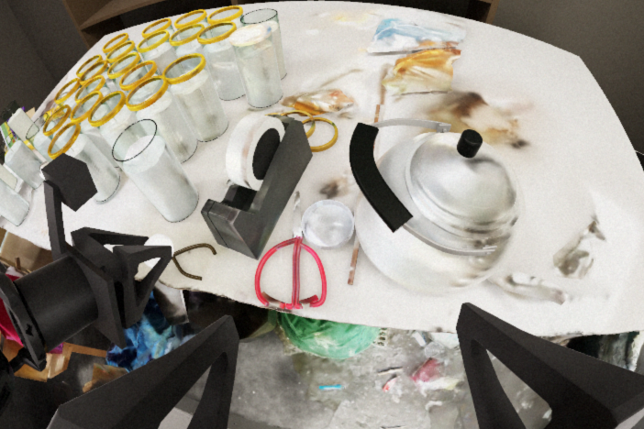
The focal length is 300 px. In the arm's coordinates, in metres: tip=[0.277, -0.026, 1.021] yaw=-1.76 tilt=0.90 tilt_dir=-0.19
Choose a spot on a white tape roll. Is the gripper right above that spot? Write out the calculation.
White tape roll: pixel (248, 170)
Spot straight below the gripper: (344, 358)
Error right in the image ≈ -0.101 m
Error up in the image ≈ 0.185 m
Image right, in the arm's axes = (cos(yaw), sin(yaw)) = (cos(-1.76), sin(-1.76)) = (-0.188, -0.982)
Image up, in the arm's axes = (-sin(yaw), cos(yaw)) = (0.982, -0.188)
Move = error right × image right + error up × image up = -0.101 × (-0.188, -0.982) + 0.185 × (0.982, -0.188) = (0.201, 0.064) m
New position = tip + move = (0.277, -0.026) + (0.201, 0.064) = (0.478, 0.038) m
Length of the move = √(0.201² + 0.064²) = 0.211 m
Lined up (within 0.02 m)? 0.211 ≥ 0.02, so no
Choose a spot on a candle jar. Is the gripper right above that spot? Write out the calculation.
Candle jar: pixel (197, 84)
Spot straight below the gripper: (344, 358)
Error right in the image ≈ -0.209 m
Error up in the image ≈ 0.351 m
Image right, in the arm's axes = (cos(yaw), sin(yaw)) = (cos(-1.76), sin(-1.76)) = (-0.188, -0.982)
Image up, in the arm's axes = (-sin(yaw), cos(yaw)) = (0.982, -0.188)
Move = error right × image right + error up × image up = -0.209 × (-0.188, -0.982) + 0.351 × (0.982, -0.188) = (0.384, 0.139) m
New position = tip + move = (0.277, -0.026) + (0.384, 0.139) = (0.661, 0.113) m
Length of the move = √(0.384² + 0.139²) = 0.408 m
Lined up (within 0.02 m)? 0.408 ≥ 0.02, so no
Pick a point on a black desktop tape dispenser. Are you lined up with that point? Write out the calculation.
Black desktop tape dispenser: pixel (252, 230)
Spot straight below the gripper: (344, 358)
Error right in the image ≈ -0.106 m
Error up in the image ≈ 0.140 m
Image right, in the arm's axes = (cos(yaw), sin(yaw)) = (cos(-1.76), sin(-1.76)) = (-0.188, -0.982)
Image up, in the arm's axes = (-sin(yaw), cos(yaw)) = (0.982, -0.188)
Move = error right × image right + error up × image up = -0.106 × (-0.188, -0.982) + 0.140 × (0.982, -0.188) = (0.157, 0.078) m
New position = tip + move = (0.277, -0.026) + (0.157, 0.078) = (0.434, 0.052) m
Length of the move = √(0.157² + 0.078²) = 0.175 m
Lined up (within 0.02 m)? 0.175 ≥ 0.02, so no
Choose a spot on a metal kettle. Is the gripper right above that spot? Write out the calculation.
Metal kettle: pixel (427, 259)
Spot straight below the gripper: (344, 358)
Error right in the image ≈ 0.082 m
Error up in the image ≈ 0.077 m
Image right, in the arm's axes = (cos(yaw), sin(yaw)) = (cos(-1.76), sin(-1.76)) = (-0.188, -0.982)
Image up, in the arm's axes = (-sin(yaw), cos(yaw)) = (0.982, -0.188)
Move = error right × image right + error up × image up = 0.082 × (-0.188, -0.982) + 0.077 × (0.982, -0.188) = (0.060, -0.095) m
New position = tip + move = (0.277, -0.026) + (0.060, -0.095) = (0.337, -0.121) m
Length of the move = √(0.060² + (-0.095)²) = 0.112 m
Lined up (within 0.02 m)? 0.112 ≥ 0.02, so no
